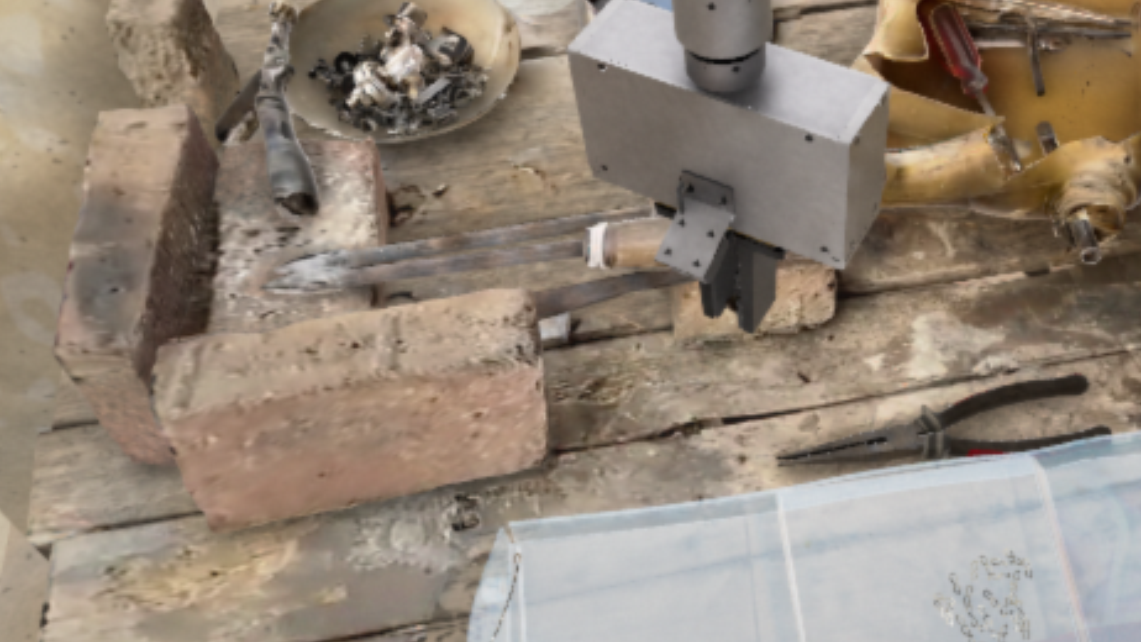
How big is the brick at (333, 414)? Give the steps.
Actual size: about 21.0 cm
Edge pixels: (165, 442), (545, 379)
Size in the image = sqrt((545 - 165)^2 + (442 - 379)^2) = 385 px
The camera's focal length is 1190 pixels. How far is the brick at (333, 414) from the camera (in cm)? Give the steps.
Distance from the camera = focal length * actual size / size in the image = 1190 * 21.0 / 385 = 64.9 cm
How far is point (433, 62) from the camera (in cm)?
97.6
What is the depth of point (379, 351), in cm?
66.4
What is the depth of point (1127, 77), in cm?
94.1
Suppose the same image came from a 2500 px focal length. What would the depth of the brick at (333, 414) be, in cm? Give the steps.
Distance from the camera = focal length * actual size / size in the image = 2500 * 21.0 / 385 = 136.4 cm
